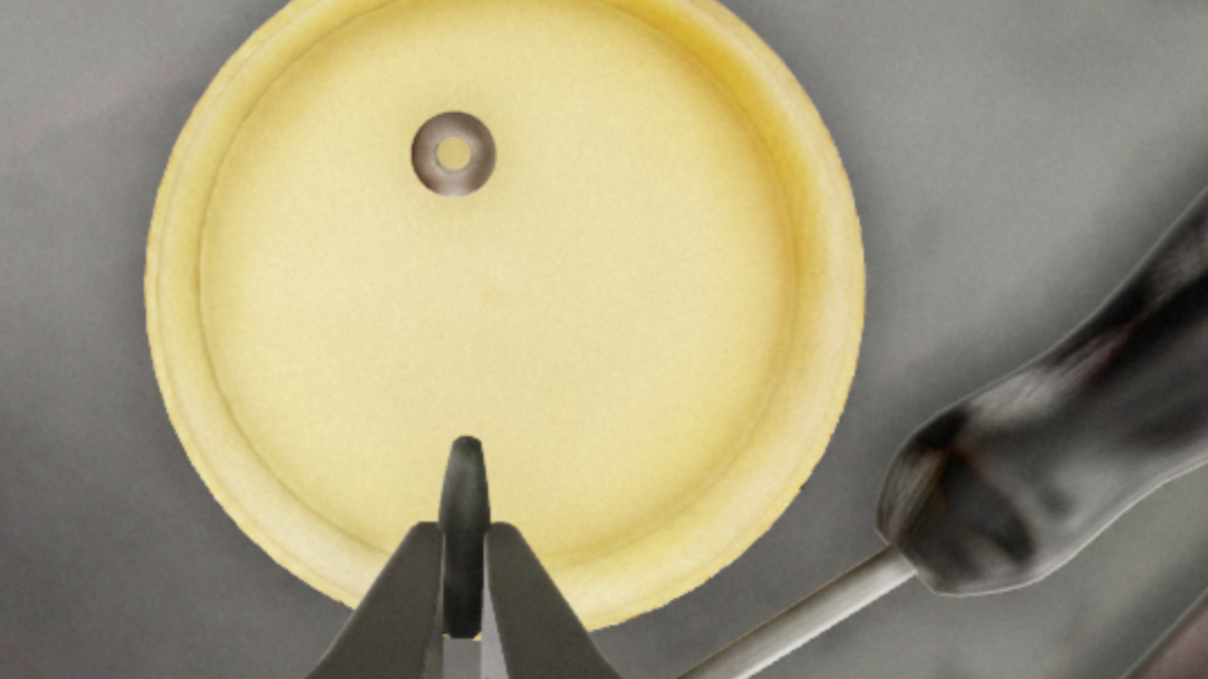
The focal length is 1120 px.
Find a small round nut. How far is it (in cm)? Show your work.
Position in the image: (473, 171)
Opposite edges: (423, 185), (484, 123)
Size in pixels = √((484 − 423)² + (185 − 123)²) = 87 px
Physical size ≈ 1.2 cm
Depth = focal length × physical size ÷ size in pixels = 1120 × 1.2 ÷ 87 = 15.4 cm
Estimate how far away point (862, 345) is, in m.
0.160
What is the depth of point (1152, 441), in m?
0.137
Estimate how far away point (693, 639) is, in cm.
16.7
